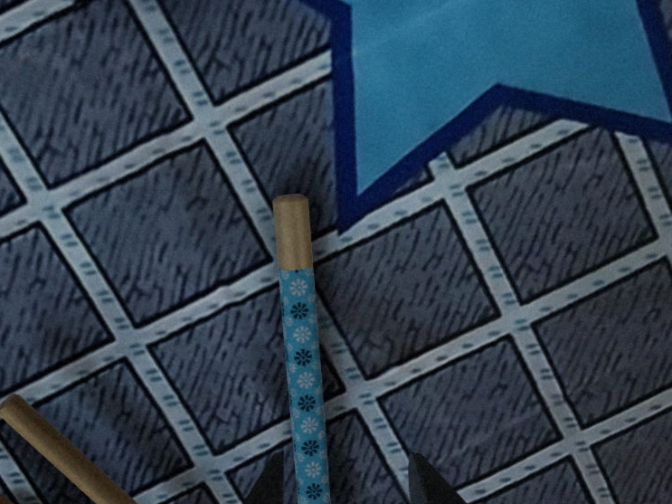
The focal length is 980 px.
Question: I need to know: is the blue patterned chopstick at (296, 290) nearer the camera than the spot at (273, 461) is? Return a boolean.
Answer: false

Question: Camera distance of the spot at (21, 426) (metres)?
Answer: about 0.228 metres

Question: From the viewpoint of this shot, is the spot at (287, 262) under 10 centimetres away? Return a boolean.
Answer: false

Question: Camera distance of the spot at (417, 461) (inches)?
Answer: about 6.4 inches

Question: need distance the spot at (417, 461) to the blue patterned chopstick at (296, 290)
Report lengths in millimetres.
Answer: about 79 millimetres

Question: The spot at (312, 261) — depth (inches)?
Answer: about 9.3 inches

